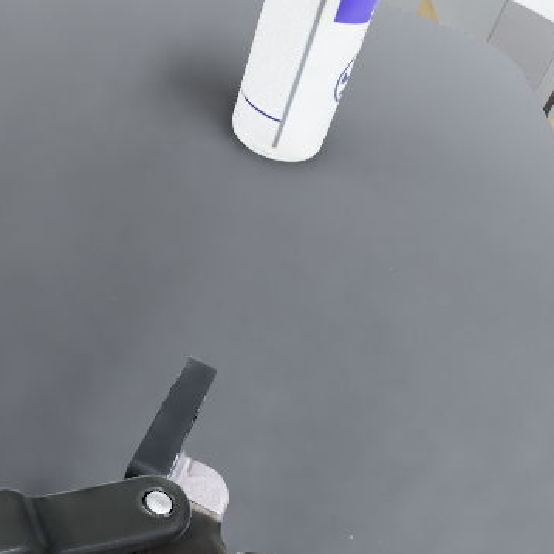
I'd like the distance from the camera to the surface at (x=62, y=192). A rough figure will do.
approx. 29 centimeters
quick check: the surface at (x=389, y=430) or the surface at (x=212, y=45) closer to cam?
the surface at (x=389, y=430)
Where along the depth axis is the surface at (x=509, y=160), counting from the camera? A rough figure will do.
approx. 45 centimeters
I want to know how far the surface at (x=304, y=222) is from the camera. A rough figure will do.
approx. 33 centimeters
How long would a straight line from the surface at (x=469, y=172) to the surface at (x=174, y=389) be? A rough figure will do.
approx. 36 centimeters
distance camera the surface at (x=469, y=172)
A rough figure will do.
approx. 42 centimeters
